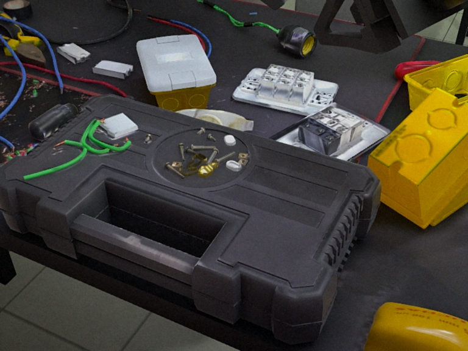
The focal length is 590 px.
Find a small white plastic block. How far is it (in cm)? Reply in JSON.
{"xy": [121, 71], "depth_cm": 76.2}
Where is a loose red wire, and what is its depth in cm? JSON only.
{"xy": [88, 81], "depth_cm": 74.9}
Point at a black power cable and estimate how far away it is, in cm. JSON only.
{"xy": [114, 35], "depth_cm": 85.3}
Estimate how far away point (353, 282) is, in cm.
50.0
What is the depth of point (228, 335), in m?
0.472
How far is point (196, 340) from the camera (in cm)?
131.7
